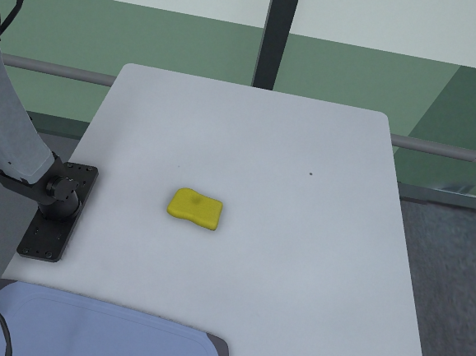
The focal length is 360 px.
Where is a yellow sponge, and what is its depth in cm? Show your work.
Location: (188, 204)
Opposite edges: (172, 199), (219, 216)
Apparent size = sqrt((219 - 172)**2 + (216 - 199)**2) = 50 px
True size ~ 9.3 cm
Depth = focal length * true size / apparent size = 360 * 9.3 / 50 = 67.0 cm
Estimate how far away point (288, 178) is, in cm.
74.6
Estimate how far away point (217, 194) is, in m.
0.705
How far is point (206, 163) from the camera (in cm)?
75.0
